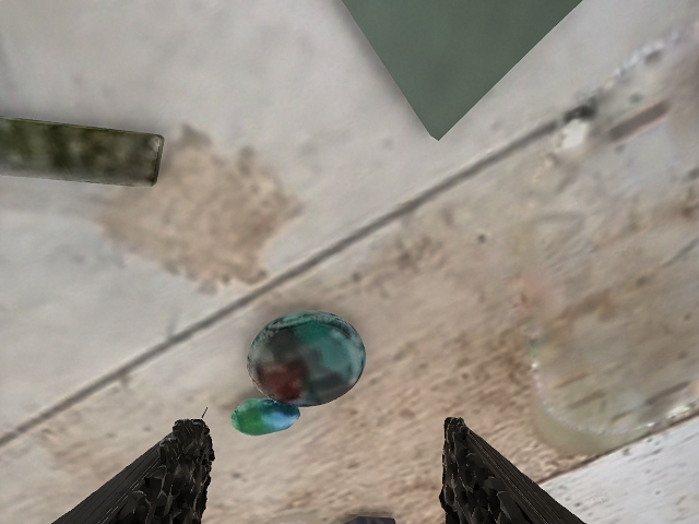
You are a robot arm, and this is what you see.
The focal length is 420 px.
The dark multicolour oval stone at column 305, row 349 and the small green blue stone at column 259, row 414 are 2.5 centimetres apart.
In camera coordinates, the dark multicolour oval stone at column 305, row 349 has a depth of 10.6 centimetres.
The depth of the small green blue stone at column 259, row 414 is 11.5 centimetres.
